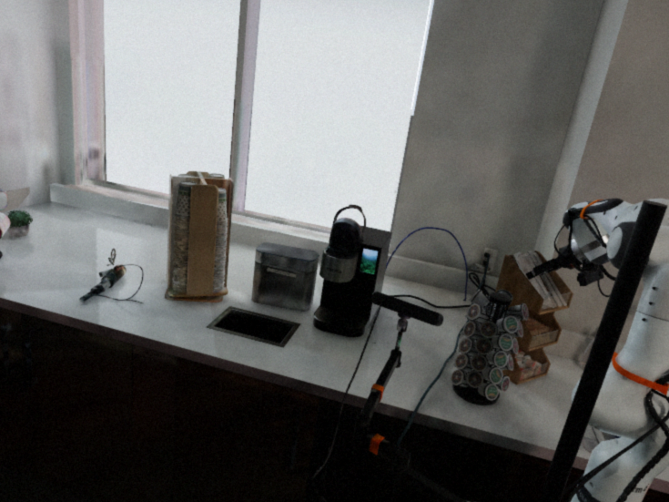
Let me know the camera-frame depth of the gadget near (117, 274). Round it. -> 2.0 m
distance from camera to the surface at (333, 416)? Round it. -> 1.6 m
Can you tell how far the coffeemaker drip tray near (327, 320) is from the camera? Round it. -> 1.9 m
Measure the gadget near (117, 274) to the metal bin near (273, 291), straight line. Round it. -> 0.6 m
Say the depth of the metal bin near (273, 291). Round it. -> 2.0 m
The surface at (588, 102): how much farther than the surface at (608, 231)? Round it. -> 0.6 m
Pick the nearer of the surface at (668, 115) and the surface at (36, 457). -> the surface at (668, 115)
